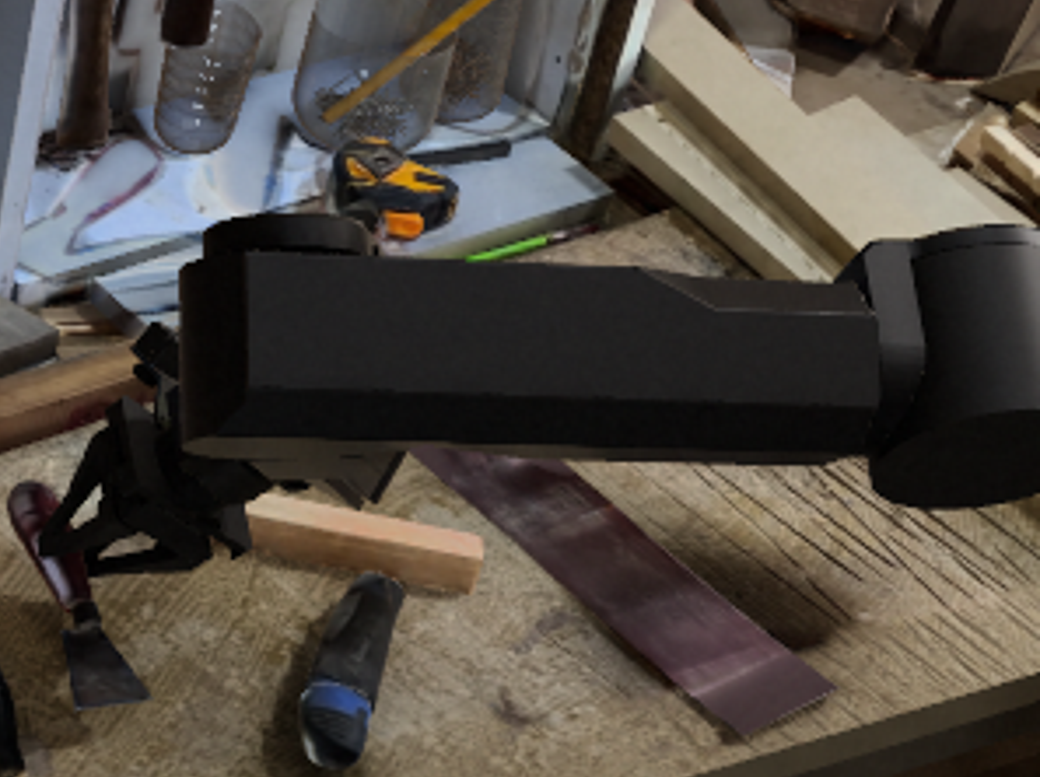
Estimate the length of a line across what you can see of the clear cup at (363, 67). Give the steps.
Physical size ≈ 10.3 cm
Endpoints: (301, 50), (444, 89)
Size in pixels = √((444 - 301)² + (89 - 50)²) = 148 px
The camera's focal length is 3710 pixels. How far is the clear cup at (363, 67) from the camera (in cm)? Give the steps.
Distance = focal length × physical size / size in pixels = 3710 × 10.3 / 148 = 258.2 cm
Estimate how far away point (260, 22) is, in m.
2.632
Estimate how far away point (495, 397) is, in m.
1.743
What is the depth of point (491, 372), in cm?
174.2
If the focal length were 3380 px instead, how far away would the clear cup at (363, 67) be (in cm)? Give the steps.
Distance = focal length × physical size / size in pixels = 3380 × 10.3 / 148 = 235.2 cm
